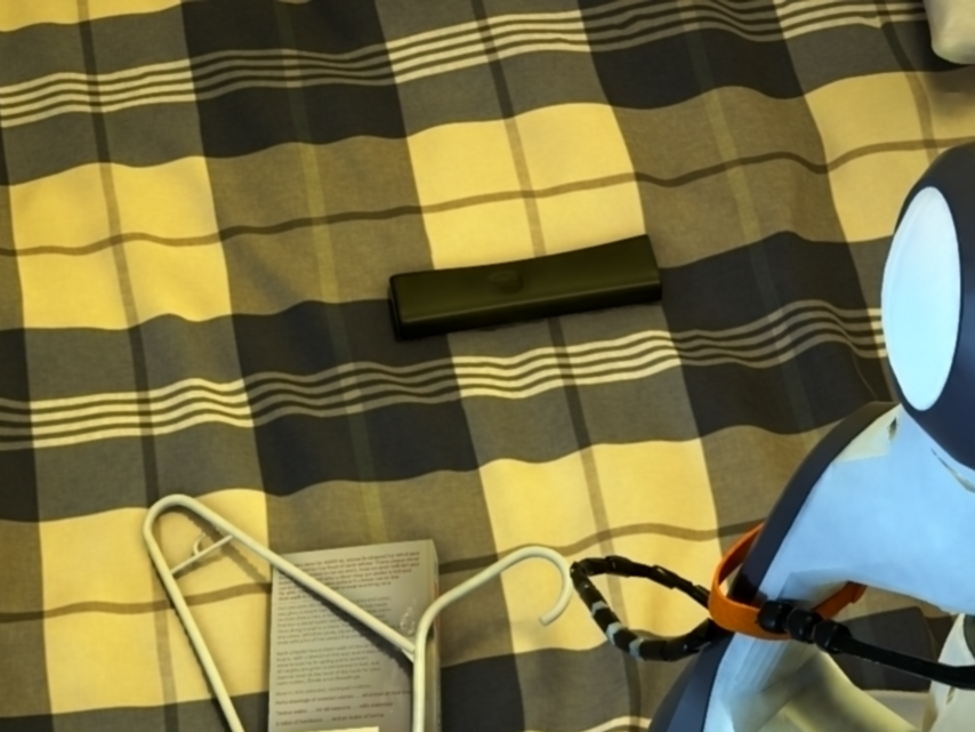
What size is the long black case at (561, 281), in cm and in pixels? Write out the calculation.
Physical span ≈ 18.8 cm
Edge pixels: (394, 309), (657, 266)
Span in pixels = √((657 - 394)² + (309 - 266)²) = 266 px
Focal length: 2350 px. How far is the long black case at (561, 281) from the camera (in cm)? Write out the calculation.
Distance = focal length · physical span / span in pixels = 2350 · 18.8 / 266 = 166.1 cm
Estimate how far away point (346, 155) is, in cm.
175.1
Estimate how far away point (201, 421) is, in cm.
162.8
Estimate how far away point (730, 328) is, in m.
1.643
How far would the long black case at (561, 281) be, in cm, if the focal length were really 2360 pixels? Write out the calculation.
Distance = focal length · physical span / span in pixels = 2360 · 18.8 / 266 = 166.8 cm
